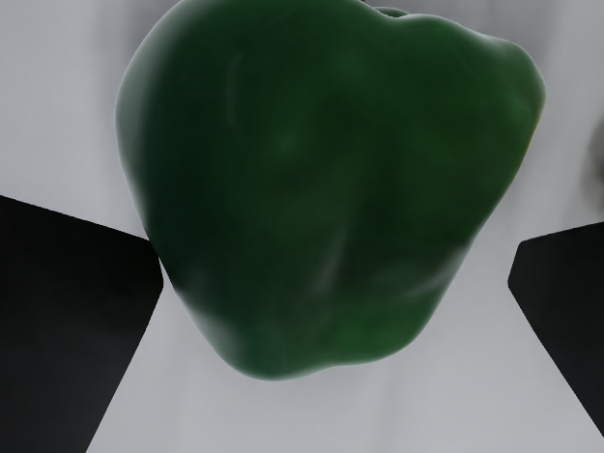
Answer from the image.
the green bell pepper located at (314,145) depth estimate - 6cm
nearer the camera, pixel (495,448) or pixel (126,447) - pixel (126,447)
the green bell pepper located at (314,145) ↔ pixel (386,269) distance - 3cm
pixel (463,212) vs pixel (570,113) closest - pixel (463,212)
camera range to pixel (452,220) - 7cm
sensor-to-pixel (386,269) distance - 8cm
